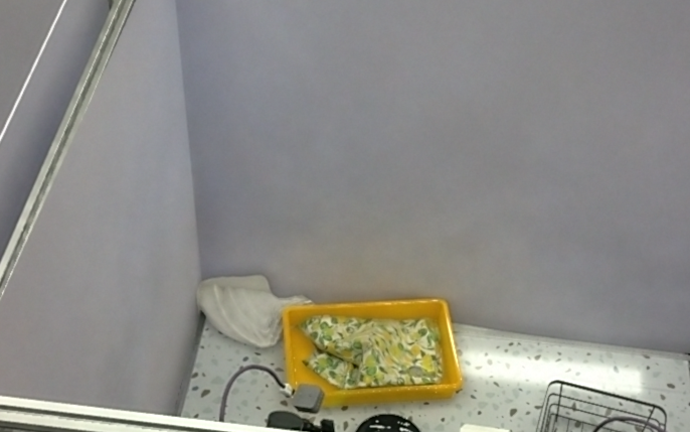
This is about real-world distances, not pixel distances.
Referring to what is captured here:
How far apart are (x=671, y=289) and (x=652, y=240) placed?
0.534ft

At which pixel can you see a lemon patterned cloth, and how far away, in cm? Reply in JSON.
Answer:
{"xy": [355, 358], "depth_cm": 246.2}

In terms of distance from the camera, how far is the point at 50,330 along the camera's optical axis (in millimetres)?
1579

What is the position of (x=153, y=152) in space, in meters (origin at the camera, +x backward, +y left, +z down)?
(-2.029, 0.341, -0.113)

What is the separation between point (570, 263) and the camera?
2.42 meters

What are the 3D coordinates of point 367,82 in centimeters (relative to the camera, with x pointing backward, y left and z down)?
(-213.3, -4.3, -25.1)

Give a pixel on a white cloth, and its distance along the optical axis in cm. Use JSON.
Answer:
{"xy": [252, 315], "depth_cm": 255.5}

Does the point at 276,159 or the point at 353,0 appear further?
the point at 276,159

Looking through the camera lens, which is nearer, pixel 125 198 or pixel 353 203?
pixel 125 198

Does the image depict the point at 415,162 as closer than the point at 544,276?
Yes

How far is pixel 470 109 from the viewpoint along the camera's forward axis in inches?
84.62

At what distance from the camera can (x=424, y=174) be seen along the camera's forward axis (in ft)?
7.50

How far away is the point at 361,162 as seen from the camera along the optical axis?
2284 millimetres

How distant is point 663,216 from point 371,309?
679 millimetres

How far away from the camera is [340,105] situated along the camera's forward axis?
2182 millimetres

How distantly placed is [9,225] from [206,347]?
2.980ft

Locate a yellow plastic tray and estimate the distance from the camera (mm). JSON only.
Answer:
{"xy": [451, 375], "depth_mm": 2474}

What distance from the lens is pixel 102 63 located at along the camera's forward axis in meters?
1.80

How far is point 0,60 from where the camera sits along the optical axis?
7.277 ft

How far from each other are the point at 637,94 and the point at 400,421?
0.84m
